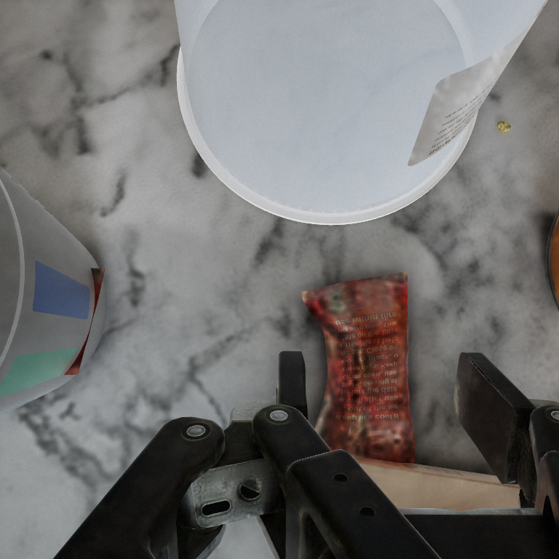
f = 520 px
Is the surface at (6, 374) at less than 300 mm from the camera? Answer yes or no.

Yes

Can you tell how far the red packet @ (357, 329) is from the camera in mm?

~179 mm

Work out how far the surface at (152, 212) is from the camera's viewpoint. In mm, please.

~193 mm

